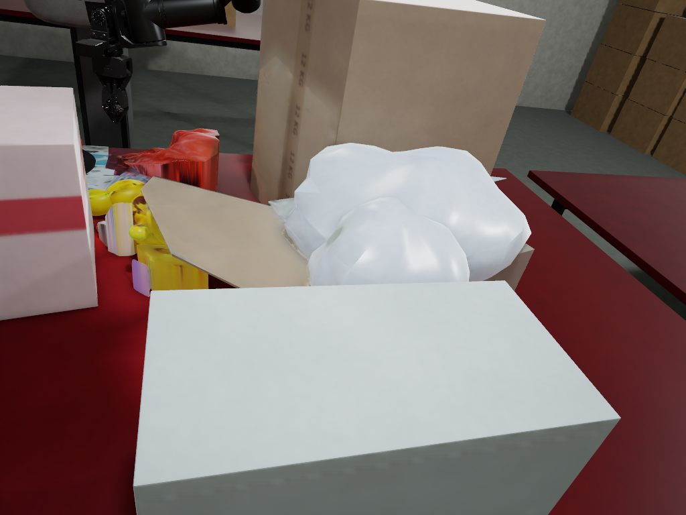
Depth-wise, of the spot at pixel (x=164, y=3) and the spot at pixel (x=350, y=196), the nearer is the spot at pixel (x=350, y=196).
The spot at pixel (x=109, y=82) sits 126 centimetres from the camera.
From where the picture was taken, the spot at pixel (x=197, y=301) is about 47 centimetres away.
